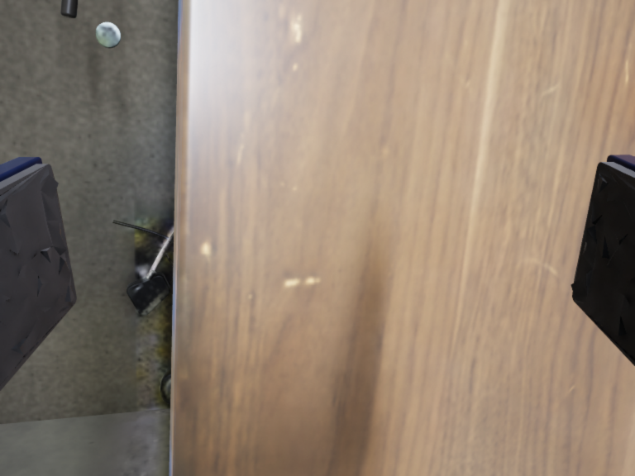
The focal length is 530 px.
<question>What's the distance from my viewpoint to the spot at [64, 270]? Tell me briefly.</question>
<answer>About 90 mm from the camera.</answer>
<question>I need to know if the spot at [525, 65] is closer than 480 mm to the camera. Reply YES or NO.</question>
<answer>YES</answer>
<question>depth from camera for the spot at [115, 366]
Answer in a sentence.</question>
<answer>I'd say 1055 mm.</answer>
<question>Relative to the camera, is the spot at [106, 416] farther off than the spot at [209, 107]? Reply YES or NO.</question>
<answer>YES</answer>
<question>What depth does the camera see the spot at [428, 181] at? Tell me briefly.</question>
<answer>Depth: 198 mm.</answer>
